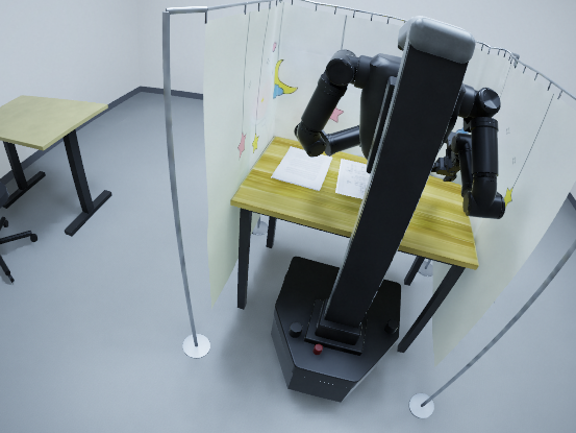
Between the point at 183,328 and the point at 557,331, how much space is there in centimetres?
246.6

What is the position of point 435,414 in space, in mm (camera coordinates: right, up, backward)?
(735, -979, -1382)

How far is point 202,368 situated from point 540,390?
1930 millimetres

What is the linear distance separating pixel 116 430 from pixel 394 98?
162.3 centimetres

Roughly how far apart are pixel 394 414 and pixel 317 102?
4.624 ft

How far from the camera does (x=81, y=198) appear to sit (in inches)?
80.12

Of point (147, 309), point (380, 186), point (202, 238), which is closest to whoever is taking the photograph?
point (380, 186)

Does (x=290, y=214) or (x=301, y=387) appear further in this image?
(x=301, y=387)

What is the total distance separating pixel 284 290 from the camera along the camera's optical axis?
5.076ft

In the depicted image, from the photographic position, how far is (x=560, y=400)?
1.39 meters

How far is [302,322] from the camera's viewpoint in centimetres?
142.2

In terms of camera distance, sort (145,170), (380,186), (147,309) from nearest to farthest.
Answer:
(380,186) < (147,309) < (145,170)

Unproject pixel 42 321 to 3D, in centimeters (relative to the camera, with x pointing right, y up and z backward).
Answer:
(-133.7, -58.6, -146.2)

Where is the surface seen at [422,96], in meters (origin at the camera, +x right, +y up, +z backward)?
(0.316, 0.278, -0.722)

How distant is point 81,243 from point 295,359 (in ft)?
5.17

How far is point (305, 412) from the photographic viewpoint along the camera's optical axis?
1.37 metres

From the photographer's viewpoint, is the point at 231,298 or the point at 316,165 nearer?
the point at 316,165

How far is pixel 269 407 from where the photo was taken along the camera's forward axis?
1.37 m

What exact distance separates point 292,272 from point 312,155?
67.6cm

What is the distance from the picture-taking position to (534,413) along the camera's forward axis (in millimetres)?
1344

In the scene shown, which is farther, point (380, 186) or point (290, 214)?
point (290, 214)

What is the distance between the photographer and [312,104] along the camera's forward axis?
1.02m

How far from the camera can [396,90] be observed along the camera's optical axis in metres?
0.74
